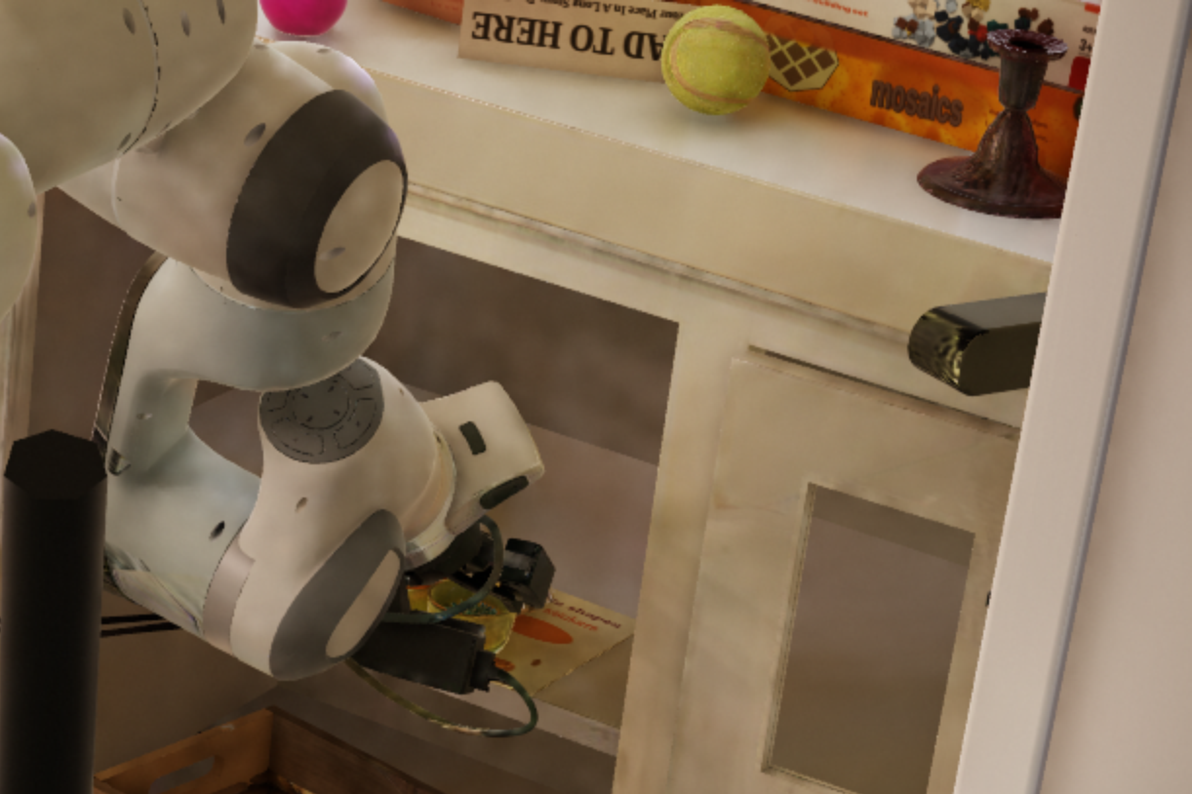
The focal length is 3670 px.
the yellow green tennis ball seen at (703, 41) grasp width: 0.06 meters.
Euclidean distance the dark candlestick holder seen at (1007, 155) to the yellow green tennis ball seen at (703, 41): 0.19 meters.
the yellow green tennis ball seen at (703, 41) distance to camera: 2.11 meters.
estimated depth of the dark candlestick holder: 2.05 meters.
